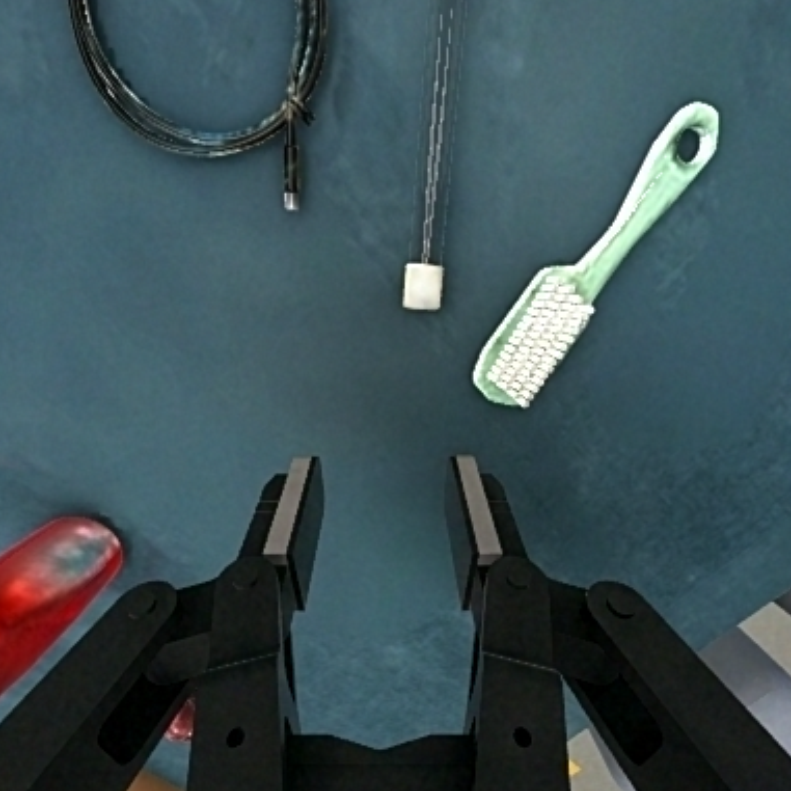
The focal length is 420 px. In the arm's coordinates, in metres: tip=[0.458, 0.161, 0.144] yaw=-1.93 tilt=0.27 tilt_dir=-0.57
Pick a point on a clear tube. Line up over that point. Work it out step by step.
Clear tube: at (428, 167)
Where the gripper would land: (373, 386)
Offset right in the image ≈ 0.026 m
Offset up in the image ≈ 0.105 m
Image right, in the arm's axes = (cos(yaw), sin(yaw)) = (cos(-1.93), sin(-1.93)) = (-0.352, -0.936)
Image up, in the arm's axes = (-sin(yaw), cos(yaw)) = (0.936, -0.352)
Move = offset right × image right + offset up × image up = 0.026 × (-0.352, -0.936) + 0.105 × (0.936, -0.352) = (0.089, -0.061) m
Goal = tip + move = (0.458, 0.161) + (0.089, -0.061) = (0.547, 0.100) m
Length of the move = √(0.089² + (-0.061)²) = 0.108 m
Lined up already (within 0.02 m)? 0.108 ≥ 0.02, so no
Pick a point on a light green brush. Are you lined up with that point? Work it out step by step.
Light green brush: at (559, 326)
Where the gripper would land: (373, 386)
Offset right in the image ≈ 0.095 m
Offset up in the image ≈ 0.035 m
Image right, in the arm's axes = (cos(yaw), sin(yaw)) = (cos(-1.93), sin(-1.93)) = (-0.352, -0.936)
Image up, in the arm's axes = (-sin(yaw), cos(yaw)) = (0.936, -0.352)
Move = offset right × image right + offset up × image up = 0.095 × (-0.352, -0.936) + 0.035 × (0.936, -0.352) = (-0.001, -0.101) m
Goal = tip + move = (0.458, 0.161) + (-0.001, -0.101) = (0.457, 0.060) m
Length of the move = √((-0.001)² + (-0.101)²) = 0.101 m
Lined up (within 0.02 m)? 0.101 ≥ 0.02, so no
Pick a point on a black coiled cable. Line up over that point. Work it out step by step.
Black coiled cable: at (92, 63)
Where the gripper would land: (373, 386)
Offset right in the image ≈ -0.116 m
Offset up in the image ≈ 0.142 m
Image right, in the arm's axes = (cos(yaw), sin(yaw)) = (cos(-1.93), sin(-1.93)) = (-0.352, -0.936)
Image up, in the arm's axes = (-sin(yaw), cos(yaw)) = (0.936, -0.352)
Move = offset right × image right + offset up × image up = -0.116 × (-0.352, -0.936) + 0.142 × (0.936, -0.352) = (0.174, 0.059) m
Goal = tip + move = (0.458, 0.161) + (0.174, 0.059) = (0.632, 0.220) m
Length of the move = √(0.174² + 0.059²) = 0.184 m
Lined up already (within 0.02 m)? 0.184 ≥ 0.02, so no
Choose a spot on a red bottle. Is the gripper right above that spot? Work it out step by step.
Red bottle: at (25, 584)
Where the gripper would land: (373, 386)
Offset right in the image ≈ -0.169 m
Offset up in the image ≈ -0.079 m
Image right, in the arm's axes = (cos(yaw), sin(yaw)) = (cos(-1.93), sin(-1.93)) = (-0.352, -0.936)
Image up, in the arm's axes = (-sin(yaw), cos(yaw)) = (0.936, -0.352)
Move = offset right × image right + offset up × image up = -0.169 × (-0.352, -0.936) + (-0.079) × (0.936, -0.352) = (-0.014, 0.186) m
Goal = tip + move = (0.458, 0.161) + (-0.014, 0.186) = (0.444, 0.347) m
Length of the move = √((-0.014)² + 0.186²) = 0.187 m
Lined up (within 0.02 m)? 0.187 ≥ 0.02, so no
